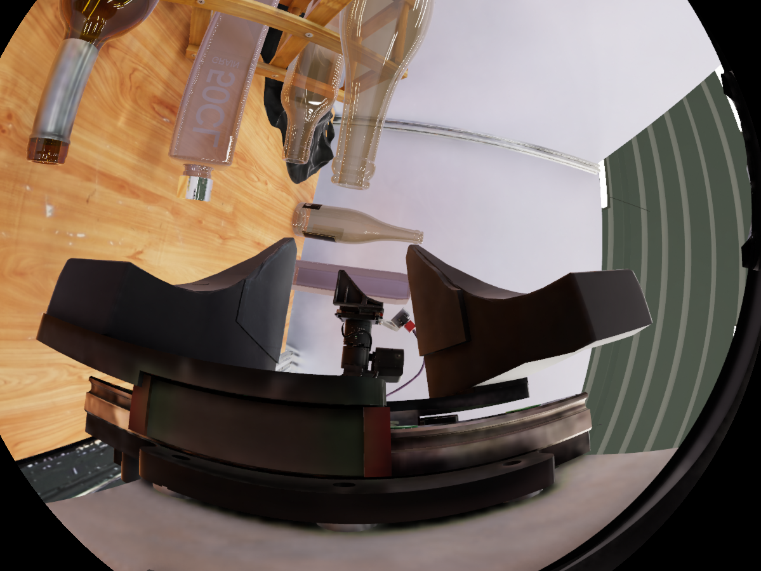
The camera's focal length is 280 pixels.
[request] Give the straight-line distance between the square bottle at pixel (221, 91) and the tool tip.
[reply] 185 mm
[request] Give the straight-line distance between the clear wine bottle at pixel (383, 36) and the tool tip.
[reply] 152 mm
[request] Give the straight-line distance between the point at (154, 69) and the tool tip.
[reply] 279 mm
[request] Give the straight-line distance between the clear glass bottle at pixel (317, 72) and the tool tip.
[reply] 214 mm
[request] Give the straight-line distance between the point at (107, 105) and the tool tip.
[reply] 255 mm
